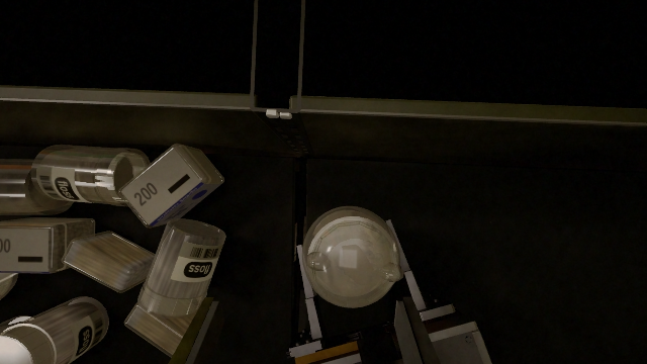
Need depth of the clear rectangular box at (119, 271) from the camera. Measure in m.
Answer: 0.267 meters
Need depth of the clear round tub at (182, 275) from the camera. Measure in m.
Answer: 0.258 meters
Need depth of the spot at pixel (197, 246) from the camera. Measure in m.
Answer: 0.260 meters
